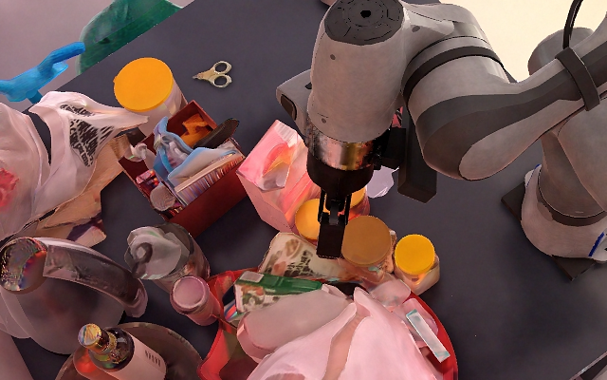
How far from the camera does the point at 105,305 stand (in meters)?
1.352

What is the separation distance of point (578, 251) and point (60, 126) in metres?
0.861

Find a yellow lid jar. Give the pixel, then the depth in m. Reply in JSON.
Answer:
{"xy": [413, 283], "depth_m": 1.288}

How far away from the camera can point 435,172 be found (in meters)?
0.883

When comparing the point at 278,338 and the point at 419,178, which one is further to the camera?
the point at 278,338

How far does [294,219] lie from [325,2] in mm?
464

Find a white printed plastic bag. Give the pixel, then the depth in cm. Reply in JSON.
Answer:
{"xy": [93, 125], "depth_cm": 143.4}

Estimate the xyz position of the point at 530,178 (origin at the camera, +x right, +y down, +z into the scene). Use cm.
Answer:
(35.9, -1.9, 134.8)

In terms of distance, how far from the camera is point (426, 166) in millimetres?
882

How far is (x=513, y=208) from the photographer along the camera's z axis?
1372mm

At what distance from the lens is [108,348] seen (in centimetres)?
117.1

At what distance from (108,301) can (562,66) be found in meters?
0.865

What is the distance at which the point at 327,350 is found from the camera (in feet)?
3.969

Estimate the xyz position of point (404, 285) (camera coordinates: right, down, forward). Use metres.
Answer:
(0.156, 0.147, 1.313)

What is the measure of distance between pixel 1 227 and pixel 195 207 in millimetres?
313

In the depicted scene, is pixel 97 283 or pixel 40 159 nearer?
pixel 97 283

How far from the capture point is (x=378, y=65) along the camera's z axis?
29.75 inches

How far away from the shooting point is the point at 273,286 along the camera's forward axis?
1297mm

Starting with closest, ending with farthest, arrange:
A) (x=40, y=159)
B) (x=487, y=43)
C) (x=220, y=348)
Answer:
1. (x=487, y=43)
2. (x=220, y=348)
3. (x=40, y=159)
